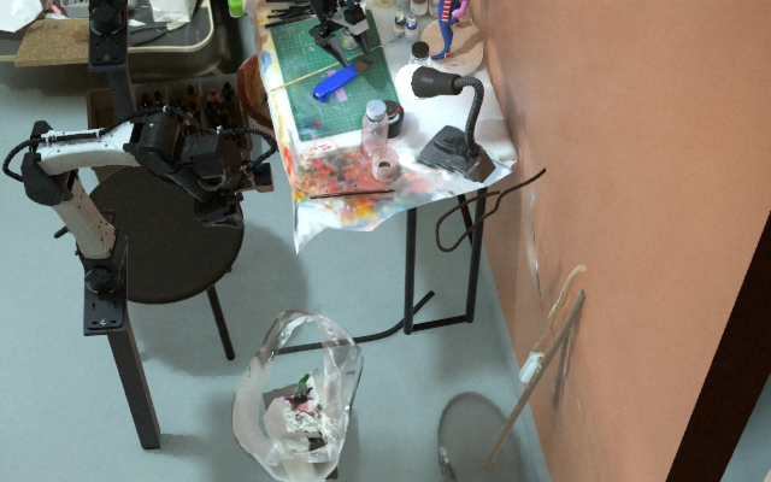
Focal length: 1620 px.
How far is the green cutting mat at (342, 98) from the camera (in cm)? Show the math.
Real size: about 22.4 cm
Edge pixels: (294, 118), (392, 79)
Size in pixels = sqrt((392 - 294)^2 + (118 - 79)^2) = 105 px
Depth = focal length * real size / size in pixels = 1620 * 22.4 / 105 = 345.6 cm
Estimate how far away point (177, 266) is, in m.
3.484
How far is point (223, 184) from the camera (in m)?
2.648
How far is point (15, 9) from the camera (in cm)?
392.8
